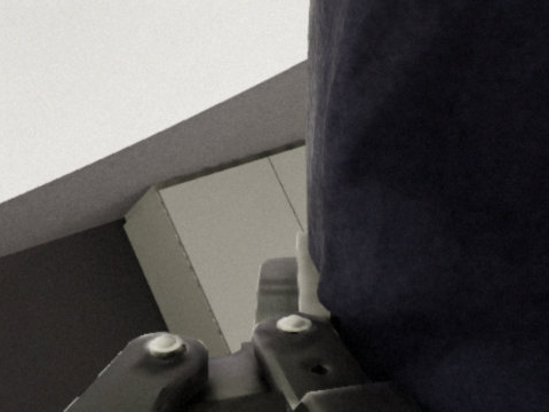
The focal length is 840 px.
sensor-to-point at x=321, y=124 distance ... 14 cm
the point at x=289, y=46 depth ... 36 cm
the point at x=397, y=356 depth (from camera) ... 13 cm
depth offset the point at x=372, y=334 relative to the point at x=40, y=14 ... -11 cm
